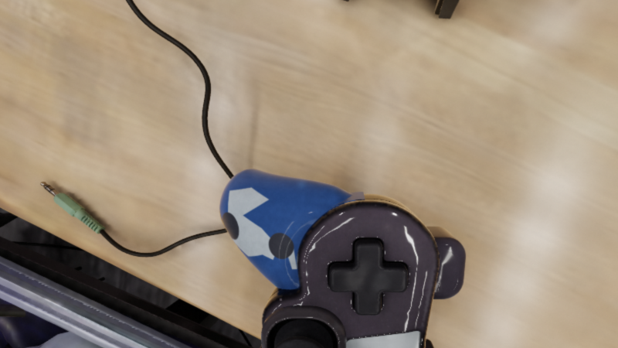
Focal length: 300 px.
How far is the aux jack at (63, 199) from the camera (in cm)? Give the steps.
Physical span: about 5.1 cm
Edges: (41, 181), (100, 230)
Span in pixels = sqrt((100 - 41)^2 + (230 - 181)^2) = 77 px
Distance = focal length * physical span / span in pixels = 300 * 5.1 / 77 = 19.9 cm
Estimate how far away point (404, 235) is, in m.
0.091
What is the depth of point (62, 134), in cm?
19.7
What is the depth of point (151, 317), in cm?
35.7
